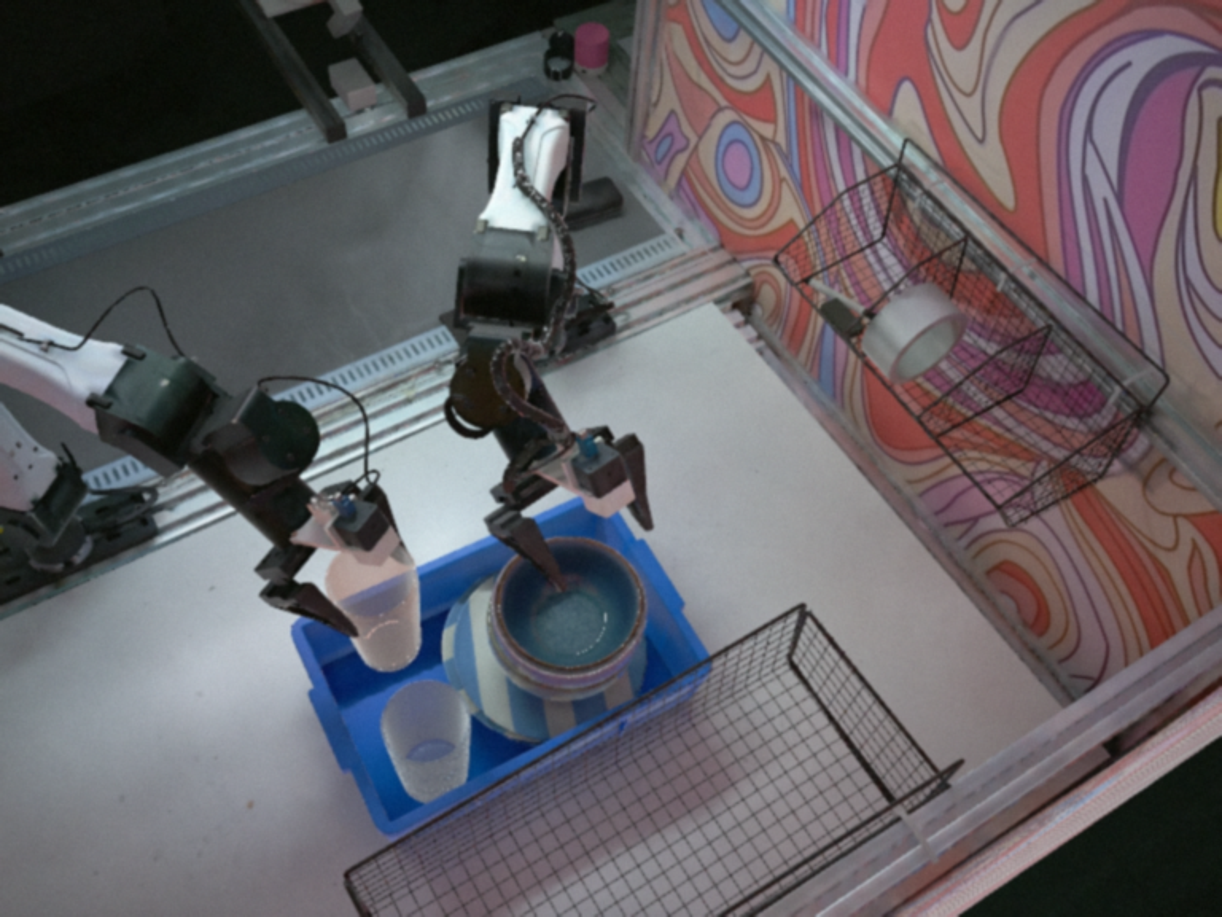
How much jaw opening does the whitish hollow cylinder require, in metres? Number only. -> 0.095
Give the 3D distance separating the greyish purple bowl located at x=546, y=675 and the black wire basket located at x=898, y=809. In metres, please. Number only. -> 0.440
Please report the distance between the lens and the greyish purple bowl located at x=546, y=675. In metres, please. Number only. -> 1.117
